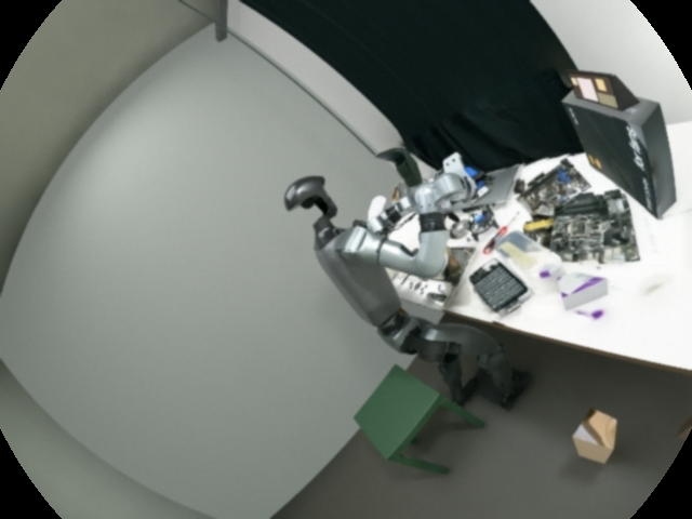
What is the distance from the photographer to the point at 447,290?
0.760 meters

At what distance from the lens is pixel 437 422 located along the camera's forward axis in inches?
46.44

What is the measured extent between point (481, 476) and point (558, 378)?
0.545m

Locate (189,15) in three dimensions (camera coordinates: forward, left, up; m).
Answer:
(0.875, 0.907, 1.416)

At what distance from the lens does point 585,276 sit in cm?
37.2

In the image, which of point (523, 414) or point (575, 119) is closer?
point (575, 119)

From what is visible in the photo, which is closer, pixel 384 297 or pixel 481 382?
pixel 384 297

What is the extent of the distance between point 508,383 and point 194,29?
2553 mm

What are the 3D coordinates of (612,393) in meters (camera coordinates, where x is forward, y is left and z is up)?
(0.564, -1.050, -0.526)

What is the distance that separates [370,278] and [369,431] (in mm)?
691

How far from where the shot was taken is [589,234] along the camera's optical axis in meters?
0.436

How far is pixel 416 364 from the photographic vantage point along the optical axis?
63.57 inches

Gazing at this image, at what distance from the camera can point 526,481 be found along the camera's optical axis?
0.610m

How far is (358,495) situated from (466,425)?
0.765 metres

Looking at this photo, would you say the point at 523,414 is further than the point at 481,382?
No

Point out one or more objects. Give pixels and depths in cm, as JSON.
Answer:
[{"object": "black motherboard", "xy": [588, 241], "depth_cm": 43.2}, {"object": "clear plastic container", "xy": [528, 266], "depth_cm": 50.0}, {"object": "stool", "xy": [401, 391], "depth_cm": 97.2}, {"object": "large black box", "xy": [627, 162], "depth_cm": 31.4}]

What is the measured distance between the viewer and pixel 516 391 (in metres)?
0.915

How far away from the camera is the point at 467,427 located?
1.024 metres
